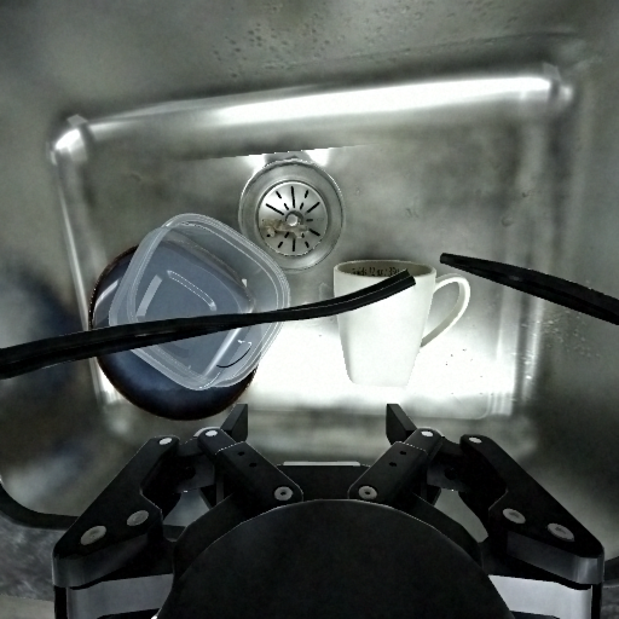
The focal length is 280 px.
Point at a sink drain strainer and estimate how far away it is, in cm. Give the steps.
Position in the image: (295, 202)
Edges: (267, 193), (317, 244)
Apparent size = √((317 - 267)² + (244 - 193)²) = 71 px
True size ≈ 8.2 cm
Distance = focal length × true size / apparent size = 280 × 8.2 / 71 = 32.3 cm
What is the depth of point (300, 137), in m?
0.288
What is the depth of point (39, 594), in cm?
26.3
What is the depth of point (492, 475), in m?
0.101
